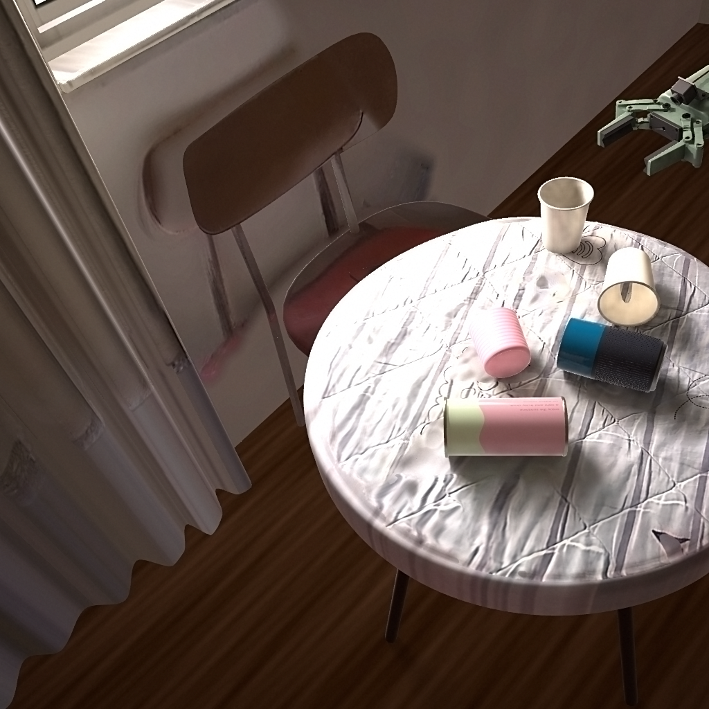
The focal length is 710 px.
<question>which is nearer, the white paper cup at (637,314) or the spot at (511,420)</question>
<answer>The closer one is the spot at (511,420).</answer>
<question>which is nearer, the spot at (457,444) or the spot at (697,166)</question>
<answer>The spot at (457,444), by the look of it.</answer>
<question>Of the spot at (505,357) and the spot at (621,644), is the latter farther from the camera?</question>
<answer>Yes.</answer>
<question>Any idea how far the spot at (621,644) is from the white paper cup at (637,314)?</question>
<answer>About 57.5 centimeters apart.</answer>
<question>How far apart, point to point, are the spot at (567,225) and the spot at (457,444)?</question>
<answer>Just about 37.0 centimeters.</answer>
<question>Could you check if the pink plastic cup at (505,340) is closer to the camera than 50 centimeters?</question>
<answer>No.</answer>
